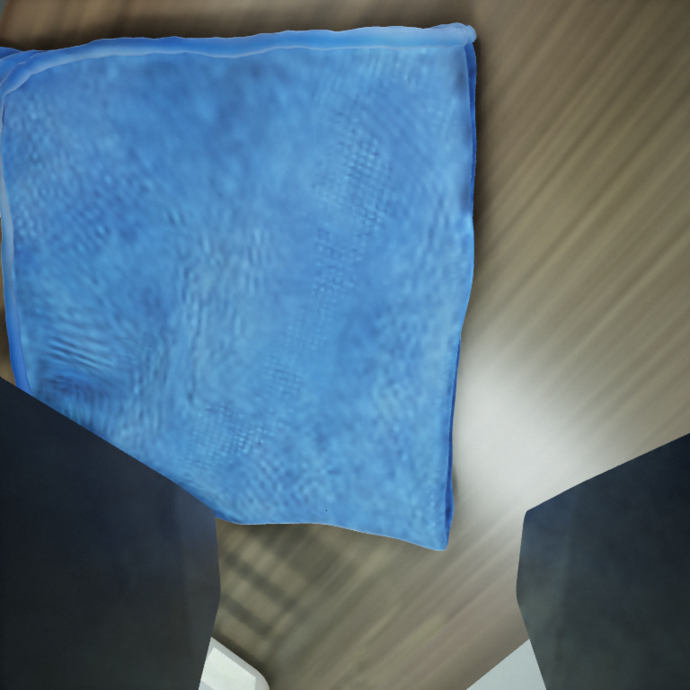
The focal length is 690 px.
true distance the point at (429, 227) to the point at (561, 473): 2.3 inches.
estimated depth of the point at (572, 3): 4.4 inches.
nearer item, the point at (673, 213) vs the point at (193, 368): The point at (673, 213).
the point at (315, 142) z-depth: 4.8 inches.
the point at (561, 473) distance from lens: 5.5 inches.
